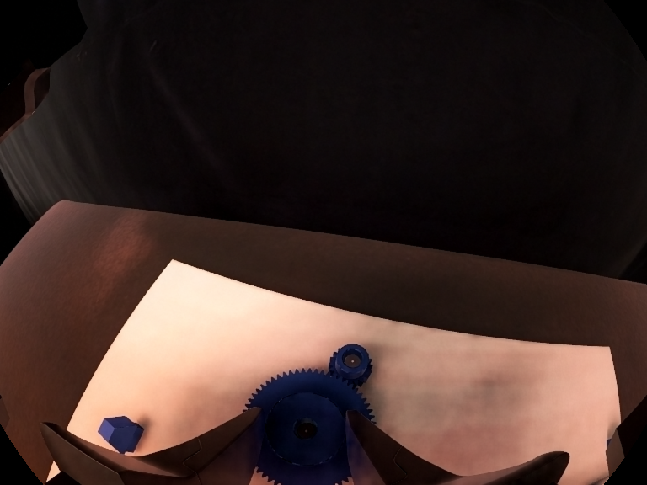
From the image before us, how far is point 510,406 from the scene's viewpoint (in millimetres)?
98

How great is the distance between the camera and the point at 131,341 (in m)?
0.13

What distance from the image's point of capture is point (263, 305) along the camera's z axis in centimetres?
15.5

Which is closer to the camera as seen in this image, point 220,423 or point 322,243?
point 220,423

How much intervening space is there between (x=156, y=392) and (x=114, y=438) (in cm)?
4.1

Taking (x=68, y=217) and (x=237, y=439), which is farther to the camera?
(x=68, y=217)

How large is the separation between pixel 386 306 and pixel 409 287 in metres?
0.02

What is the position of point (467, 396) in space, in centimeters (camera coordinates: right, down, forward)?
(8.0, 8.6, 10.8)

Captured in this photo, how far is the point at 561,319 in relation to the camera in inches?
5.49

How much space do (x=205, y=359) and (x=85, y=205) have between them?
1.122 feet

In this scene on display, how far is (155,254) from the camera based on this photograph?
195mm

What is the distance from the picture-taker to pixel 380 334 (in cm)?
14.1

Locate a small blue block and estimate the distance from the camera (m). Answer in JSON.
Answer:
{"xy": [125, 432], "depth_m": 0.075}

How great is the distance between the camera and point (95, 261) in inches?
7.33

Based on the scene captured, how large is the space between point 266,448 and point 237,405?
0.105 feet

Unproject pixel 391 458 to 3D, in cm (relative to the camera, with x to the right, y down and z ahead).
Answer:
(1.7, 5.5, 4.7)

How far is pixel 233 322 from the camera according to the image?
146mm
